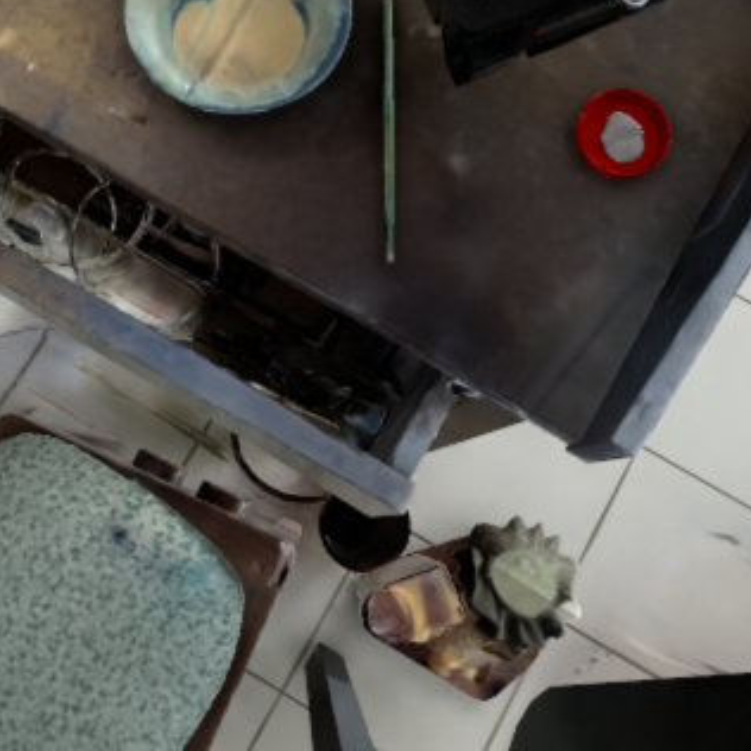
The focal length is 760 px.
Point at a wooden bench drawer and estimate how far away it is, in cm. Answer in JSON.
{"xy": [357, 476], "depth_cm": 41.5}
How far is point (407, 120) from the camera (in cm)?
42.7
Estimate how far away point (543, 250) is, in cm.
41.5
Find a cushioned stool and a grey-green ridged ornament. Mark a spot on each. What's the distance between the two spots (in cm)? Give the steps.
Cushioned stool: pixel (238, 545), depth: about 73.8 cm
Grey-green ridged ornament: pixel (531, 576), depth: about 98.2 cm
Difference across the image: about 37.1 cm
Depth difference = 98.2 - 73.8 = 24.4 cm
Distance = sqrt(difference across the image^2 + depth difference^2) = sqrt(37.1^2 + 24.4^2) = 44.4 cm
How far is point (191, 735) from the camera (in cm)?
70.0
